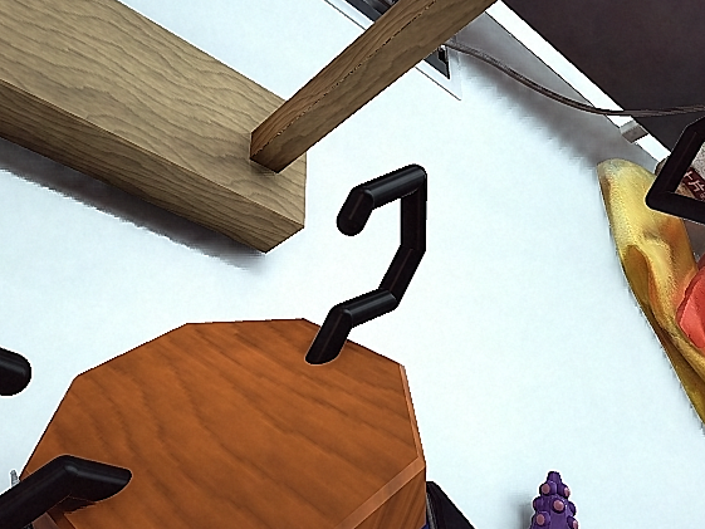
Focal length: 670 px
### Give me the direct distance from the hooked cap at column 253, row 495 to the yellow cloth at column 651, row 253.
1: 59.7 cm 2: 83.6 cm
1

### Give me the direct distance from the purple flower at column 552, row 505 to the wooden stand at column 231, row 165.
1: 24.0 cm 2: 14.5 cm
1

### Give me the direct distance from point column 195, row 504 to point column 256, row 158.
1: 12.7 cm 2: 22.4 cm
2

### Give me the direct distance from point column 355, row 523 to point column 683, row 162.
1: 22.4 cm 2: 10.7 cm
2

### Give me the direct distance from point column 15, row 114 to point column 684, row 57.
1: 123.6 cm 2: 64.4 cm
2

